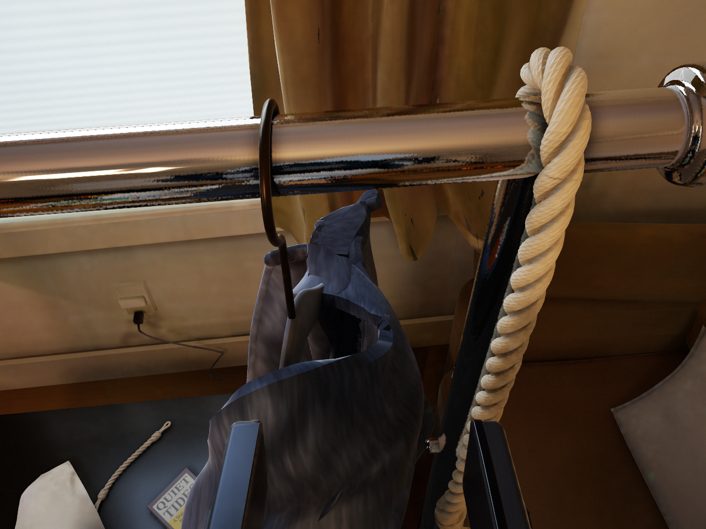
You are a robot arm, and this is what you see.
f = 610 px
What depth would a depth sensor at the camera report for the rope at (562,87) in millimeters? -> The rope at (562,87) sits about 155mm away.
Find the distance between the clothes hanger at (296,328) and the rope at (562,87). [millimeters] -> approx 122mm
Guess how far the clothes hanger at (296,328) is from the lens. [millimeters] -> 224mm from the camera.
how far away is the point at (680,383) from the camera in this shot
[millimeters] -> The point at (680,383) sits about 1256mm away.
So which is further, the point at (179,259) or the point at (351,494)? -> The farther one is the point at (179,259).
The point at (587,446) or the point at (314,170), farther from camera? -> The point at (587,446) is the farther one.
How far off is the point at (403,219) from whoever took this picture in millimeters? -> Its depth is about 1188mm.
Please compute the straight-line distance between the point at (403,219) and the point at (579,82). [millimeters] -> About 1038mm.
